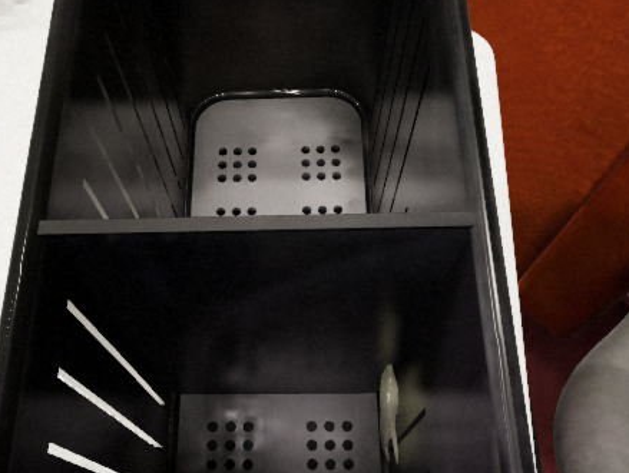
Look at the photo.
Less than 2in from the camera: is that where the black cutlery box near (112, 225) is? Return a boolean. false
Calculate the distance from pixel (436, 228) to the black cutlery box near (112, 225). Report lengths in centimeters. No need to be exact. 4cm
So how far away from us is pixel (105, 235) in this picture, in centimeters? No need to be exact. 9cm
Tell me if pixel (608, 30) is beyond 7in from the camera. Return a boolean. true
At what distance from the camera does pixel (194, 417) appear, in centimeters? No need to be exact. 17cm
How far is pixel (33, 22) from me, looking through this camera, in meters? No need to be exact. 0.24m
